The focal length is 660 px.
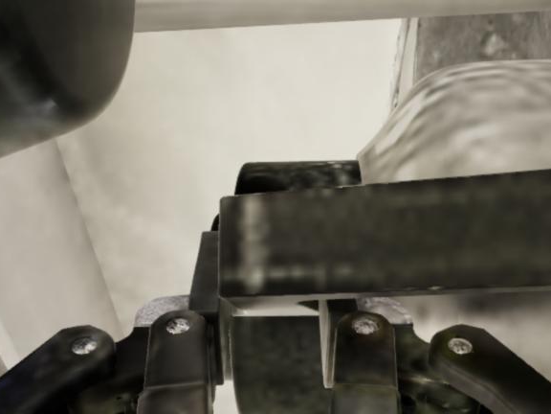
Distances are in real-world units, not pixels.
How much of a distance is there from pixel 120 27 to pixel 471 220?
0.147m

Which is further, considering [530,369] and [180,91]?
[180,91]

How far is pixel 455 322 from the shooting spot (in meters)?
0.166

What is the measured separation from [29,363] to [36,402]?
11 millimetres

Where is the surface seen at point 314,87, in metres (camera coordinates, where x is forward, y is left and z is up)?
(0.694, -0.041, 0.126)

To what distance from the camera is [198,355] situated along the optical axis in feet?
0.415

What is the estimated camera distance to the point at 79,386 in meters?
0.124

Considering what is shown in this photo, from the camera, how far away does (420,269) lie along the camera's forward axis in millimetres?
128

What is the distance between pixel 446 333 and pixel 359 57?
56.6 centimetres

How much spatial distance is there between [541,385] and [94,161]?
71.6cm

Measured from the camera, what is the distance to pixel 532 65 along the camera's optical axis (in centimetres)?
20.5

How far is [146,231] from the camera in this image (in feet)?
2.771

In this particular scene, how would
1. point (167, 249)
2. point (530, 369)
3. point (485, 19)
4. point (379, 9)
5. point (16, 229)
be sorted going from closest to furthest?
point (530, 369), point (379, 9), point (485, 19), point (16, 229), point (167, 249)

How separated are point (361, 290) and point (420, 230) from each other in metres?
0.017

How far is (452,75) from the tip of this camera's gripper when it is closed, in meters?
0.084

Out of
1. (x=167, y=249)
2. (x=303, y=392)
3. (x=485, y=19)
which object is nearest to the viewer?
(x=303, y=392)

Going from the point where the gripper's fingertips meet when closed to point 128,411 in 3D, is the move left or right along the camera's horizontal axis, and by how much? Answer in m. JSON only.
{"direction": "left", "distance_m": 0.030}

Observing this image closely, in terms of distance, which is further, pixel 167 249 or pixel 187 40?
pixel 167 249

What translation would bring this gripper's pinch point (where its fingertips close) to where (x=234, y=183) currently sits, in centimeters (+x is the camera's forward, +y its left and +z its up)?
(60.4, 4.8, 4.3)

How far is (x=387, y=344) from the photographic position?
13.0 centimetres

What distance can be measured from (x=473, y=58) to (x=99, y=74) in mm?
513

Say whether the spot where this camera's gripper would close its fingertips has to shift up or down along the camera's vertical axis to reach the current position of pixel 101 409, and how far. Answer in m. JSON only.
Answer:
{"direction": "down", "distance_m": 0.026}

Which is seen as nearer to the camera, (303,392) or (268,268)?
(268,268)

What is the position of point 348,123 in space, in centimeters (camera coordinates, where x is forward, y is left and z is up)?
(71.8, -8.0, 9.2)

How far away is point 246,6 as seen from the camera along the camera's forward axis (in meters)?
0.334

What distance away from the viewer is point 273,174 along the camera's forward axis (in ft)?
0.725

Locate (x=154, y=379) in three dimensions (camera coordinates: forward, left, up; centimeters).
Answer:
(12.1, 2.2, -3.2)
